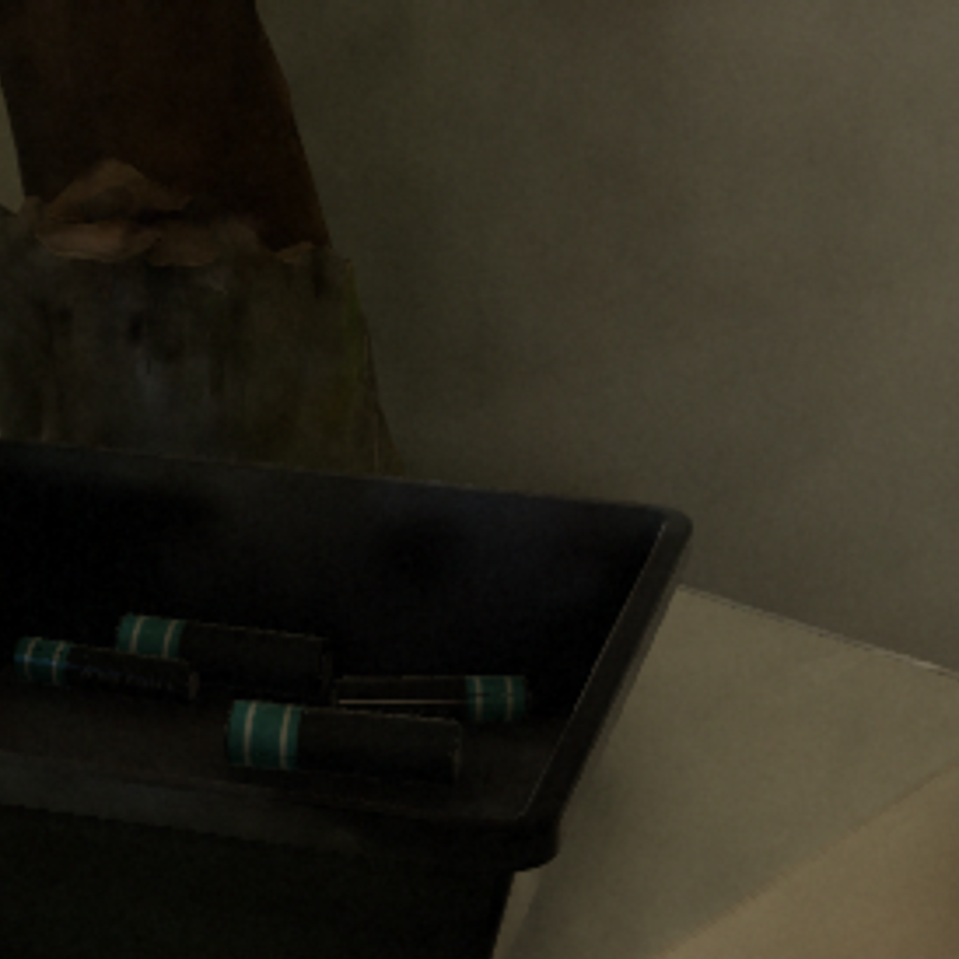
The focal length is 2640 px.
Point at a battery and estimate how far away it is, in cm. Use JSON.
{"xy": [358, 733], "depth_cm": 55.3}
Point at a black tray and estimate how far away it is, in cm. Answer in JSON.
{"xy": [82, 799], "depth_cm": 45.3}
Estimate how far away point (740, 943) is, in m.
0.53
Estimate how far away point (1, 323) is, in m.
0.66
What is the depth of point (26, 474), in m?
0.62
